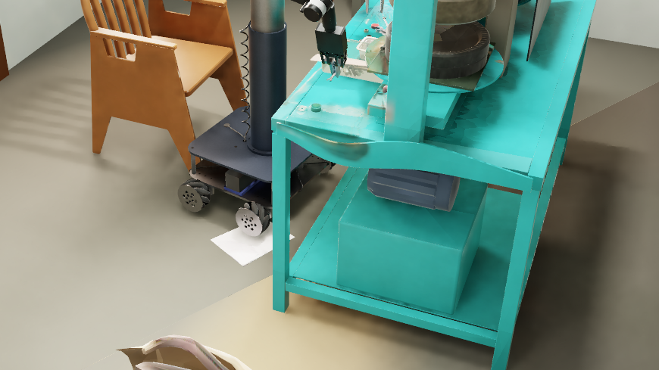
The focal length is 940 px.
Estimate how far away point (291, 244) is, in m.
3.955
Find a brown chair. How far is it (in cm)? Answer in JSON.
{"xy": [189, 56], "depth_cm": 445.3}
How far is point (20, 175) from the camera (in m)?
4.392
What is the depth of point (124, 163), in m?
4.475
